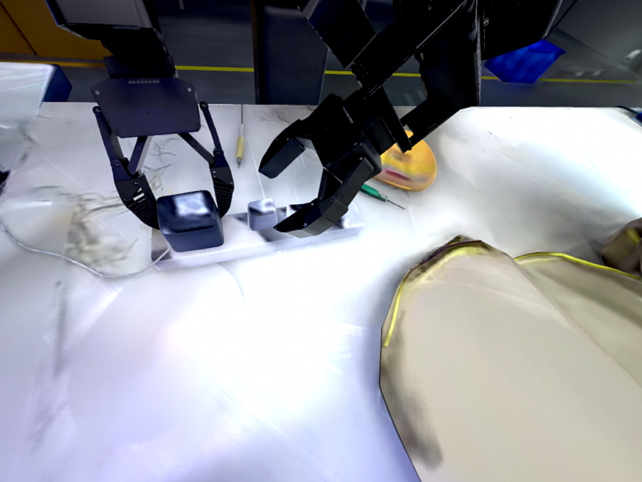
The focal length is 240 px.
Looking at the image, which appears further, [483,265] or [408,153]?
[408,153]

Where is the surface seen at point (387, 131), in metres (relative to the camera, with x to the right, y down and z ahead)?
(0.063, -0.105, 0.229)

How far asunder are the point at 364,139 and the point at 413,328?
0.20 metres

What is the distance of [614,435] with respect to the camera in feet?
0.72

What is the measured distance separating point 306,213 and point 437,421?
0.22 meters

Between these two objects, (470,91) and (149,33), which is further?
(470,91)

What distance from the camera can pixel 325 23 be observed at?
14.0cm

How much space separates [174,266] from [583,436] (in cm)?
44.5

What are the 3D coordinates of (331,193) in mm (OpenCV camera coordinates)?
(11, -49, 247)

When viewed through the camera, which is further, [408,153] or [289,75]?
[289,75]

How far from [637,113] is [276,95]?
1.38 m

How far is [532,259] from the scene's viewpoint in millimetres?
421

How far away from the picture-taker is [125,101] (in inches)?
8.26

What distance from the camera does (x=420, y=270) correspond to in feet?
1.01

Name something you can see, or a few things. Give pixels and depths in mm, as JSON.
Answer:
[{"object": "dark rounded cube", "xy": [198, 231], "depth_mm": 263}]

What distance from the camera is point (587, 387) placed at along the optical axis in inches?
9.76

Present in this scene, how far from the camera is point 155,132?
0.745 ft

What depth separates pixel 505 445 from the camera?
0.656 feet
